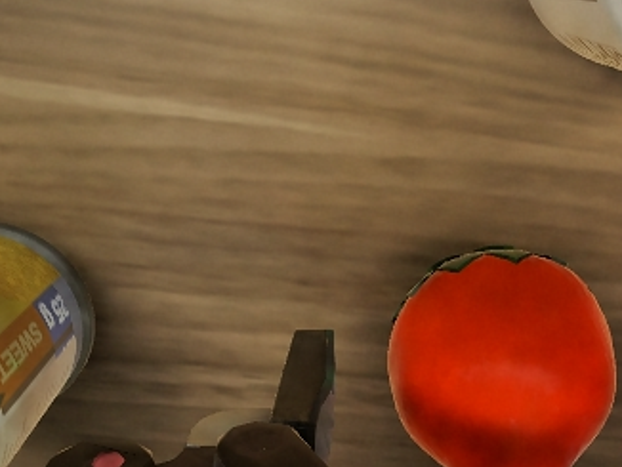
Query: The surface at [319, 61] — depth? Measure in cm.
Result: 17.6 centimeters
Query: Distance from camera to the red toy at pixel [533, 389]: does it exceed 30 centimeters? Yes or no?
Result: No
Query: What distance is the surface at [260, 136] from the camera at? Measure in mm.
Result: 181 millimeters
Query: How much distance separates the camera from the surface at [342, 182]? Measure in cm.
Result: 18.3 centimeters
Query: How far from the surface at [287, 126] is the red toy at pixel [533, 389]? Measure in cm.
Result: 7.3 centimeters
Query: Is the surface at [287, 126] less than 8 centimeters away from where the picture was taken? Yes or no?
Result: No
